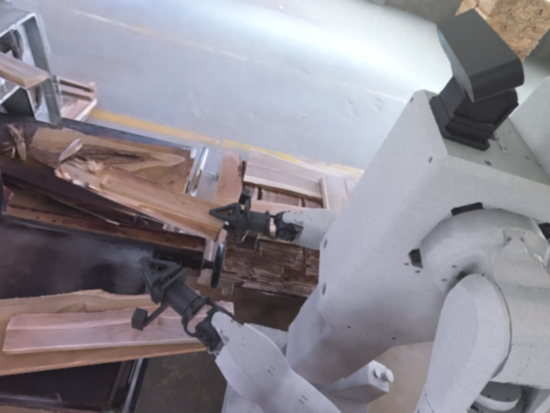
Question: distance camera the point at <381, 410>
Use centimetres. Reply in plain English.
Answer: The point at <381, 410> sits about 170.6 cm away.

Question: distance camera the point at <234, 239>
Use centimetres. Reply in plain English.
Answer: The point at <234, 239> sits about 155.7 cm away.

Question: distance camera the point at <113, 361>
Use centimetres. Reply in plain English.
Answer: The point at <113, 361> sits about 72.5 cm away.

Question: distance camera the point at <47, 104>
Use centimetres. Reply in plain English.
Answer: The point at <47, 104> sits about 129.9 cm away.

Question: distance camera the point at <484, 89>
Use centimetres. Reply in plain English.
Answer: The point at <484, 89> sits about 33.6 cm away.

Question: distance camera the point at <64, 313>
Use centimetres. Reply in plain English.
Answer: The point at <64, 313> sits about 72.5 cm away.

